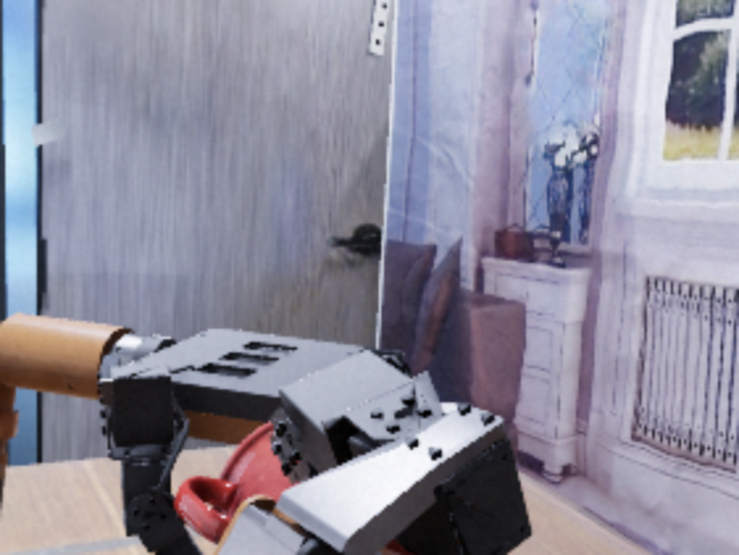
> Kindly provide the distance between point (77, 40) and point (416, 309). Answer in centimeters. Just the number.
114.1
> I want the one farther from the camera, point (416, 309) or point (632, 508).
point (416, 309)
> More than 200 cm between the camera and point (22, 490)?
no
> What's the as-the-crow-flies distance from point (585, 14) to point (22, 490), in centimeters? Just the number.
82.9
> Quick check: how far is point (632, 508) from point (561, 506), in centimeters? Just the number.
10.7
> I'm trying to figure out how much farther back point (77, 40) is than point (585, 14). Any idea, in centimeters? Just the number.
101.8
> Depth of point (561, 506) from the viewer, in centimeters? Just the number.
104.3
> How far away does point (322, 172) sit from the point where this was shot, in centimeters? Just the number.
237.9
